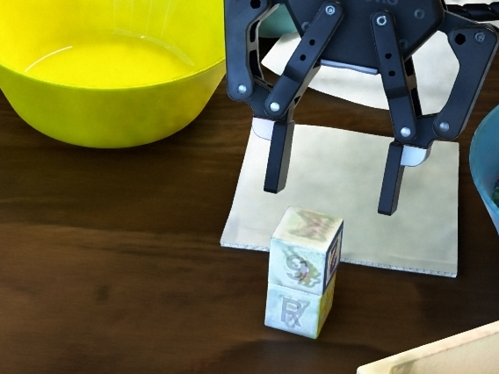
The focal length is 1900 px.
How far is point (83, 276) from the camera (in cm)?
103.1
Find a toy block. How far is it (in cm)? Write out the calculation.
Position in the image: (319, 246)
Opposite edges: (295, 289), (314, 211)
Size in the image = sqrt((314 - 295)^2 + (289 - 211)^2) = 80 px
Physical size: about 4.1 cm
Depth = focal length * physical size / size in the image = 1900 * 4.1 / 80 = 97.4 cm
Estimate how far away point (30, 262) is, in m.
1.039
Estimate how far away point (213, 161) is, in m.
1.113
